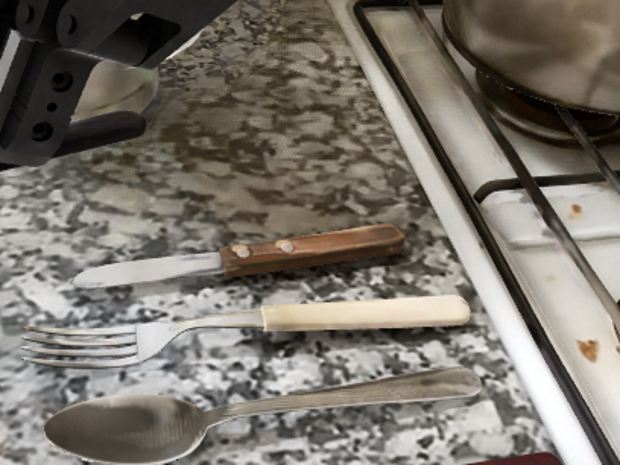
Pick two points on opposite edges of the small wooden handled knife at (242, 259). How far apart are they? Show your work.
Real size ≈ 15.7 cm
Endpoints: (71, 285), (405, 236)
Size in the image = √((405 − 71)² + (285 − 236)²) = 338 px
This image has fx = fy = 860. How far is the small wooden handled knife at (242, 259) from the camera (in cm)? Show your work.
Depth = focal length × real size / size in the image = 860 × 15.7 / 338 = 39.9 cm
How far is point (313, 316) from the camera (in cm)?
38.3
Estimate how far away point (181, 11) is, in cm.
21.4
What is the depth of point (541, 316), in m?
0.440
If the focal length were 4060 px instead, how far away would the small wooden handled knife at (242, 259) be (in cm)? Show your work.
Depth = focal length × real size / size in the image = 4060 × 15.7 / 338 = 188.6 cm
